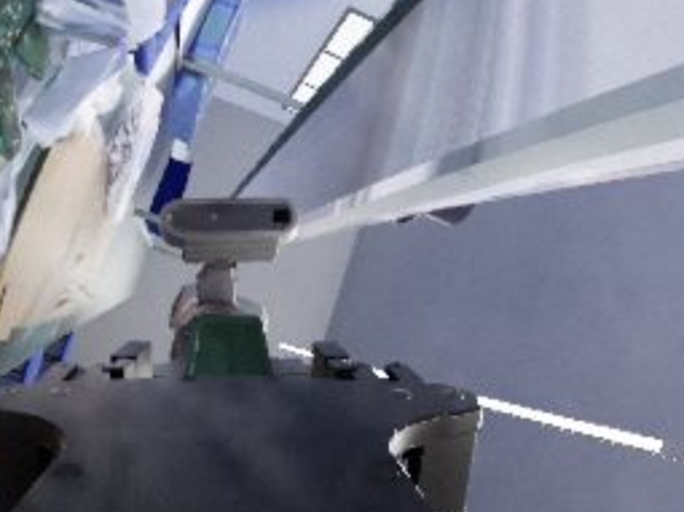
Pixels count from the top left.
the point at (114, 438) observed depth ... 57 mm.
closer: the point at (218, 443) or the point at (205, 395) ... The point at (218, 443).
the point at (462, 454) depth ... 77 mm.
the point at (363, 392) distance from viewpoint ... 86 mm.
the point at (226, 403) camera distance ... 76 mm.
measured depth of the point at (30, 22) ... 278 mm.
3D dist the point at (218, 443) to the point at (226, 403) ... 17 mm.
